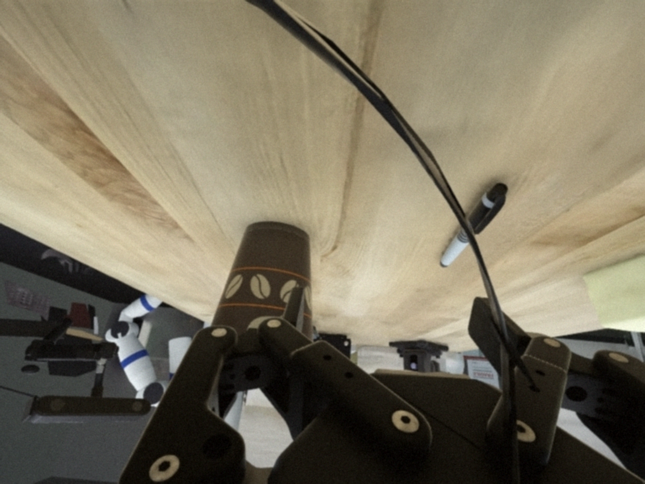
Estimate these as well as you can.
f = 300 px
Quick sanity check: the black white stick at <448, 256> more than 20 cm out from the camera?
yes
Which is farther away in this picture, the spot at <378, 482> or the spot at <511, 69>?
the spot at <511, 69>
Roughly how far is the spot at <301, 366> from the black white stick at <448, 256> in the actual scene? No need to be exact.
21 cm
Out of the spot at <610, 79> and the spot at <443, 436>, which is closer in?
the spot at <443, 436>
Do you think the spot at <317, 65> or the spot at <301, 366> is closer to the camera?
the spot at <301, 366>
